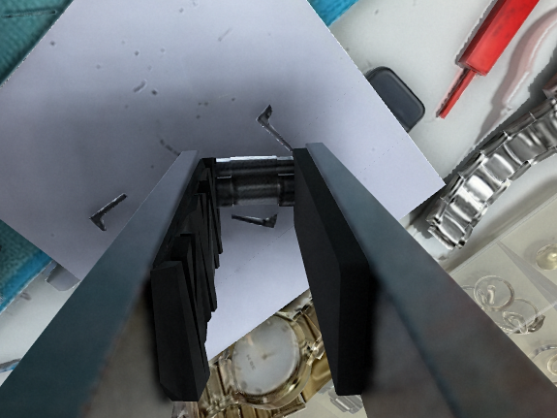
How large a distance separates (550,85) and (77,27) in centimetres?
14.6

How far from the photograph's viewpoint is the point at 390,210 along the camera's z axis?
0.437ft

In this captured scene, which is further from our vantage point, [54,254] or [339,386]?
[54,254]

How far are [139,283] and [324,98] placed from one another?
0.304 feet

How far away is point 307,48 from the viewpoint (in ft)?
0.361

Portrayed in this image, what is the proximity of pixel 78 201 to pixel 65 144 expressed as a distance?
0.019 m

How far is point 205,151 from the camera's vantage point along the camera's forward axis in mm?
120

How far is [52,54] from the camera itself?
0.343 ft

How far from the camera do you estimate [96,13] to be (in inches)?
3.99

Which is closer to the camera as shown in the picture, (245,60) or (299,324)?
(245,60)

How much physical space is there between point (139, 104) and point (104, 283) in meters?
0.088

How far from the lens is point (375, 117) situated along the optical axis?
0.119 metres

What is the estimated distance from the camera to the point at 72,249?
5.12 inches

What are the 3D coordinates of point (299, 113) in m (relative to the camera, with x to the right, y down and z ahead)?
(0.006, -0.029, 0.117)

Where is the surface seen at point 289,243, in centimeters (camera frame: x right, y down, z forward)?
(0.4, 1.2, 13.5)

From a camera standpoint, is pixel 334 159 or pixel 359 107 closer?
pixel 334 159

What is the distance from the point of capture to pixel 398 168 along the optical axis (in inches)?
4.99
